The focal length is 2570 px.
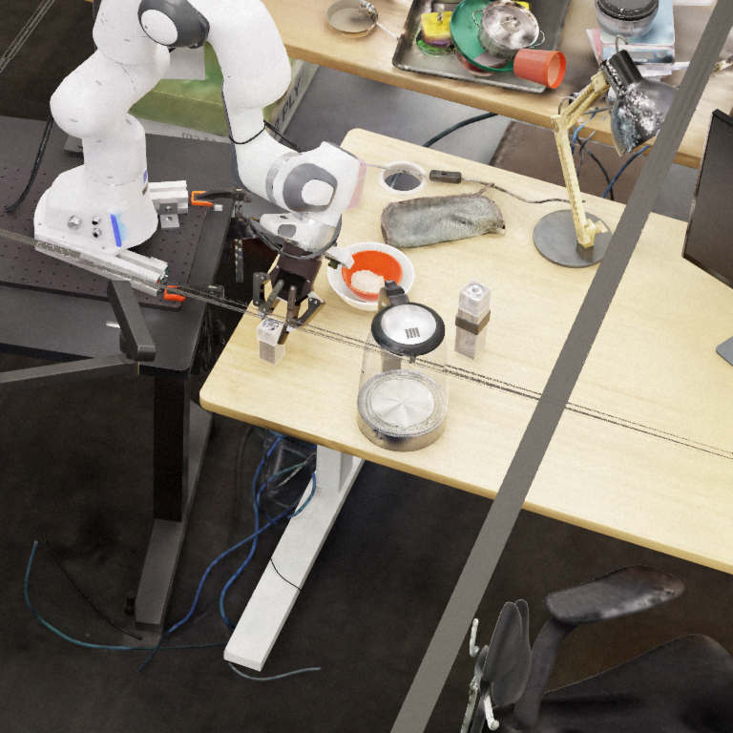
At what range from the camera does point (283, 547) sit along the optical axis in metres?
5.217

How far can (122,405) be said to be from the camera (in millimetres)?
5504

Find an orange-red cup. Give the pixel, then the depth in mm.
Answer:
(540, 63), 5101 mm

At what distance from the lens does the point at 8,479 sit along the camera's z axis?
17.564ft

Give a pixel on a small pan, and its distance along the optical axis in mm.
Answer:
(350, 19), 5297 mm

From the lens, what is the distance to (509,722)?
4.419 m

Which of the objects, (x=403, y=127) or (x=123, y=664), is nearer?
(x=123, y=664)

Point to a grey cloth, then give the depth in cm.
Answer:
(402,223), 476.1 cm

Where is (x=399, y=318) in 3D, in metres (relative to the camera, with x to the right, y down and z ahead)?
(0.055, -0.080, 4.288)

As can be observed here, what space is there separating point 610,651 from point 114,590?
3.289ft

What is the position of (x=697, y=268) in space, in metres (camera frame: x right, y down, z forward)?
(0.610, -0.180, 4.737)

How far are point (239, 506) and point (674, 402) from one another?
1169 mm

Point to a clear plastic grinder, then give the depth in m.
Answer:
(466, 333), 4.521 m

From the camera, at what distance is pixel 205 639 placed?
509.7cm

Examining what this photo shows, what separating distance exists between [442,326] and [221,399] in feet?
1.442

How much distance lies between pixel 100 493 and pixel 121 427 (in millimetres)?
187

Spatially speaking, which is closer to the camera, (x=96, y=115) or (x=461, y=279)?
(x=96, y=115)

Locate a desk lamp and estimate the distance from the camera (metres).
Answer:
(579, 227), 4.680 metres

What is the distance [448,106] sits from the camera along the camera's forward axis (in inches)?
240.66

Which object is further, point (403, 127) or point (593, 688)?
point (403, 127)

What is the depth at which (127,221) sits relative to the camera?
4599mm

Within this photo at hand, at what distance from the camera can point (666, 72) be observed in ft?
16.957

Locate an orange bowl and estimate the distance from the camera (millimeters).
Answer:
(389, 269), 4661 millimeters
